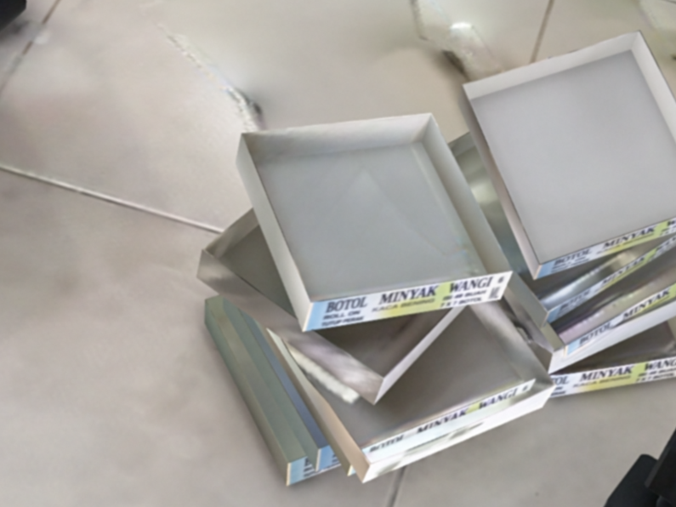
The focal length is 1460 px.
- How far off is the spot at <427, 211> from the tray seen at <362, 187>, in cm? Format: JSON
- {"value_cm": 4.7}
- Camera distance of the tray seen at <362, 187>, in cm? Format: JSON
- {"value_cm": 100.6}
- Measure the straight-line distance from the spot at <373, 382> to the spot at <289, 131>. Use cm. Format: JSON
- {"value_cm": 19.0}
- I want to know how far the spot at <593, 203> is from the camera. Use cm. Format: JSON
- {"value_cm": 103.3}
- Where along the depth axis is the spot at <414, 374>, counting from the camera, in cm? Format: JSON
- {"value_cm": 96.7}
